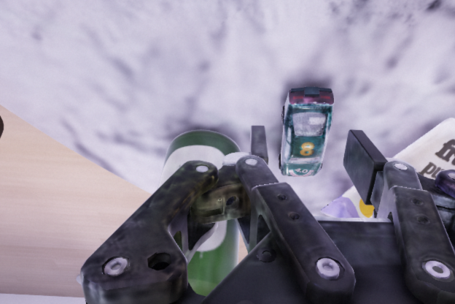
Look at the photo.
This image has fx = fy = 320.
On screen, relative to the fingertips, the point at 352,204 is lower.
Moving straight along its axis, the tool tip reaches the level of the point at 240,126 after 0.024 m.
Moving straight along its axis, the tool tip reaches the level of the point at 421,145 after 0.006 m.
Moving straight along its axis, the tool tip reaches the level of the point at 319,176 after 0.041 m.
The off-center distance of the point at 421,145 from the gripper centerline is 0.068 m right.
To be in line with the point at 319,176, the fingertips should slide 0.020 m right.
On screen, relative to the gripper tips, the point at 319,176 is lower.
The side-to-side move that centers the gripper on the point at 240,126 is 0.035 m left.
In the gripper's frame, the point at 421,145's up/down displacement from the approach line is 0.006 m down.
